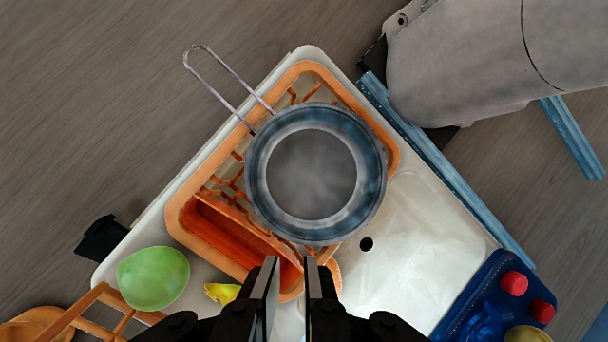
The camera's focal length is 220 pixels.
Operator: More than 30 cm between the camera and the orange drying rack at (187,210)? True or false?
Robot: false
Operator: What depth does the camera see the metal pan at (330,204) at? A rough figure will do. Tell me briefly.
Robot: Approximately 18 cm.
Operator: What's nearer the camera in this picture, the spot at (18,257) or the spot at (588,38)? Tell me briefly.
Robot: The spot at (588,38) is nearer.
